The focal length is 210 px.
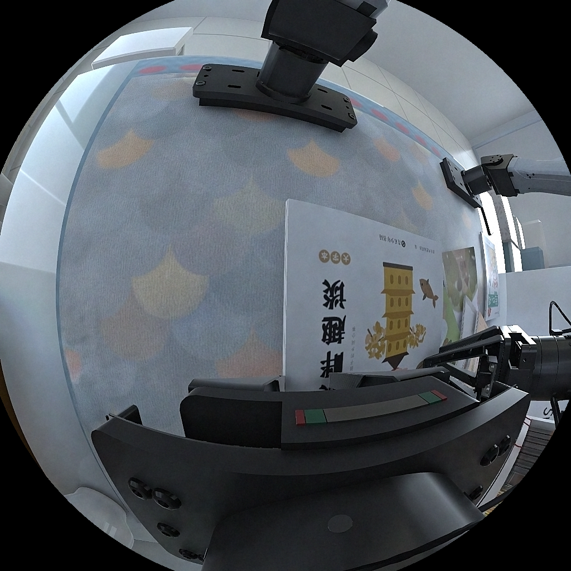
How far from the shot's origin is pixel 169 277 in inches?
5.88

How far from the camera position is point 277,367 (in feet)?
0.575

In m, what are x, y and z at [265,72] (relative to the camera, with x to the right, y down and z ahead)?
(-0.020, -0.219, 0.137)

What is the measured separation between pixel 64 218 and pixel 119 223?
0.073 m

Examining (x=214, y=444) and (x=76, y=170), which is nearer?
(x=214, y=444)

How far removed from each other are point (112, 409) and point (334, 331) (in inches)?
7.92

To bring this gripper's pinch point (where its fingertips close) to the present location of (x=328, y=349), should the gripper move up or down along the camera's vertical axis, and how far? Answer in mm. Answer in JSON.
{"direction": "up", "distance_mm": 25}

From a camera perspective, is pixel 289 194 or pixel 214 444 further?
pixel 289 194

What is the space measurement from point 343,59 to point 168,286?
0.841 feet

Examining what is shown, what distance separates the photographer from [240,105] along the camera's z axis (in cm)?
17.0

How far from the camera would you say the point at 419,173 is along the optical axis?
276 millimetres

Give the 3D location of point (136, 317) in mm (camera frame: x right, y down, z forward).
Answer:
(-119, 25, 138)

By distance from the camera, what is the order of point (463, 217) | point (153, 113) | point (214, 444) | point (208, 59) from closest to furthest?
point (214, 444) < point (153, 113) < point (208, 59) < point (463, 217)

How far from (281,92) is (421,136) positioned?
356 millimetres

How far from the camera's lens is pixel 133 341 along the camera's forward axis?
0.135m

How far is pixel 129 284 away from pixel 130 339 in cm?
4.5

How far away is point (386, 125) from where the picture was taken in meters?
0.261

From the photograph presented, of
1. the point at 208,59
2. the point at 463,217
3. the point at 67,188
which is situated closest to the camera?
the point at 67,188

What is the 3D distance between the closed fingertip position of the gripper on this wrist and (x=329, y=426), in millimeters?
96

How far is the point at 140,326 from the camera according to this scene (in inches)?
5.45

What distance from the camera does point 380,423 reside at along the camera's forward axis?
0.030m

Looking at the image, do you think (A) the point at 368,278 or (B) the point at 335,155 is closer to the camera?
(A) the point at 368,278

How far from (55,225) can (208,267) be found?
0.172 meters

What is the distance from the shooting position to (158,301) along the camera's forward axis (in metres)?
0.145

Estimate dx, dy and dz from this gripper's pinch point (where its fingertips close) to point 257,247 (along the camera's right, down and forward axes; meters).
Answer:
(-0.036, -0.094, 0.056)

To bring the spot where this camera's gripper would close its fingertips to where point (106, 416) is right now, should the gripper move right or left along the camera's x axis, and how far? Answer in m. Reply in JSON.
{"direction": "left", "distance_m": 0.050}

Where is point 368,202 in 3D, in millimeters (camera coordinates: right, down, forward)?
(98, -98, 223)
